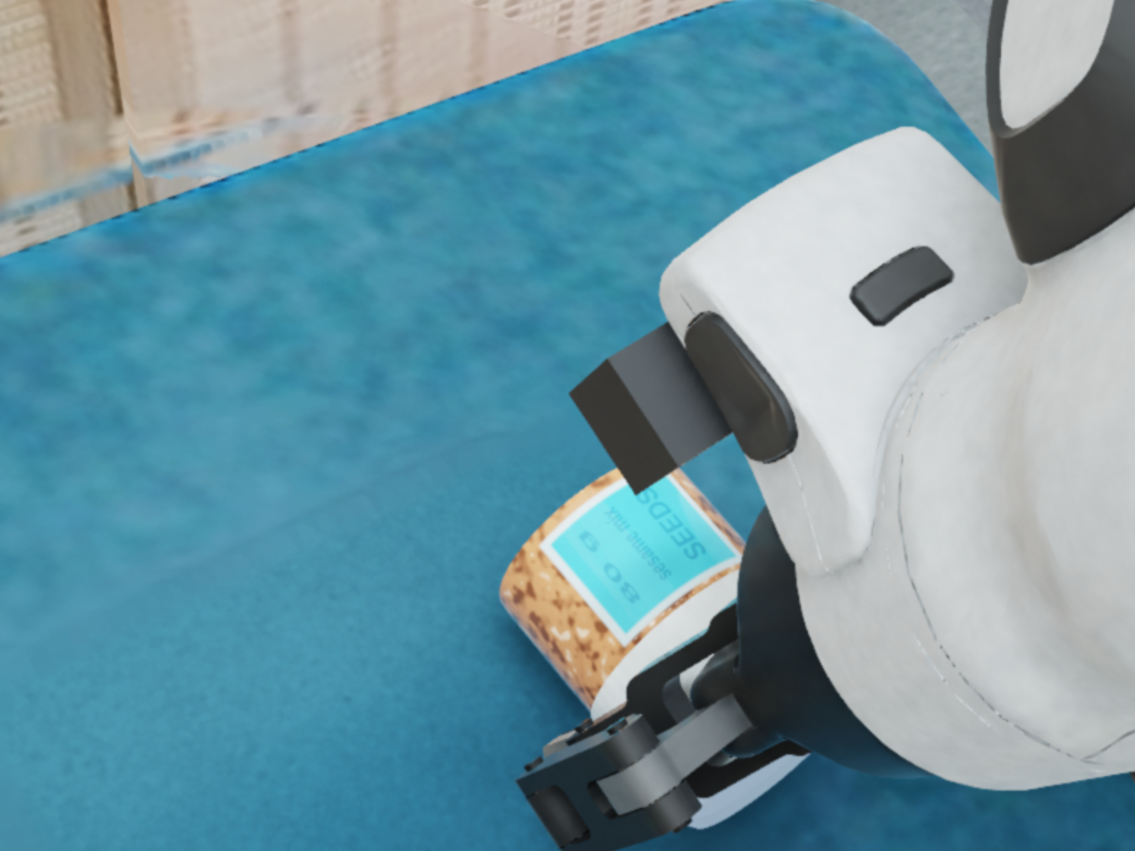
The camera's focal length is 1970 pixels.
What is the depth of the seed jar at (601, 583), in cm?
53.6
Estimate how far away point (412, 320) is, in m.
0.618
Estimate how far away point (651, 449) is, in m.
0.384
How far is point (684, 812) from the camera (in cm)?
42.4
